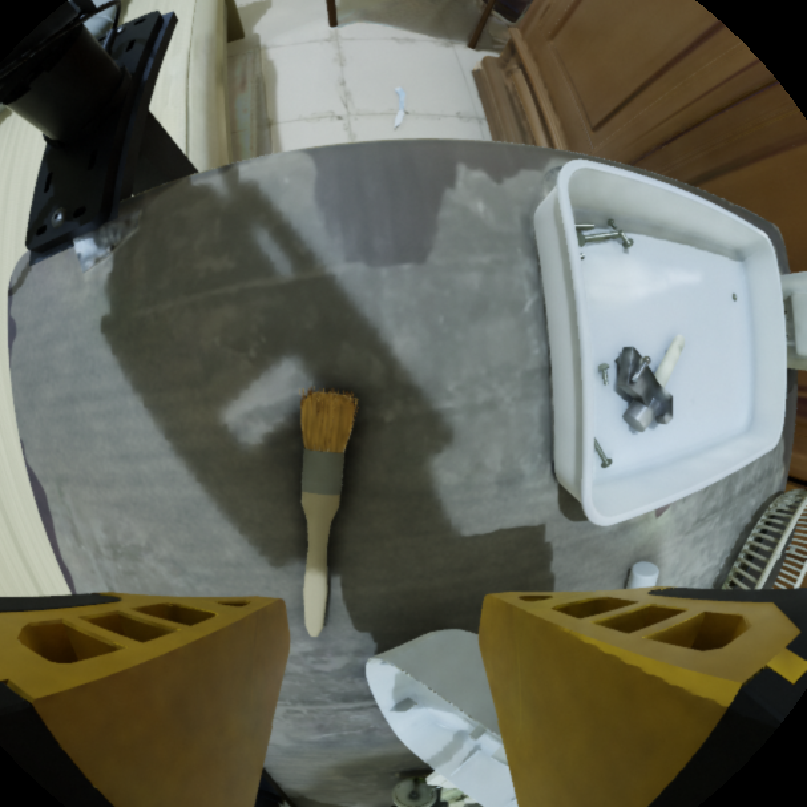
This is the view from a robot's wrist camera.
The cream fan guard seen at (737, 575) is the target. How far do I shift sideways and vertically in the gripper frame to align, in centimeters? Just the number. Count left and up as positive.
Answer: -37.8, -13.7
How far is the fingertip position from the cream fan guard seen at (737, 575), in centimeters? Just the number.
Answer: 42.5
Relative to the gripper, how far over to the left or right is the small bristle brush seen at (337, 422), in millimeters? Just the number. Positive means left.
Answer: 20
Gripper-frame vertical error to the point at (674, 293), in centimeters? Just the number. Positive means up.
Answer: 11.8
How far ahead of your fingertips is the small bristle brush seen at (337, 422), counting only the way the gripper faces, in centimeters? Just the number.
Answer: 8.3
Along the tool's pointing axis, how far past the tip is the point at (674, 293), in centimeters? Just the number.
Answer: 10.0
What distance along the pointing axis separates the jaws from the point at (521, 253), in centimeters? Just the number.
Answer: 9.2
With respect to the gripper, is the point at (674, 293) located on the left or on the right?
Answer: right
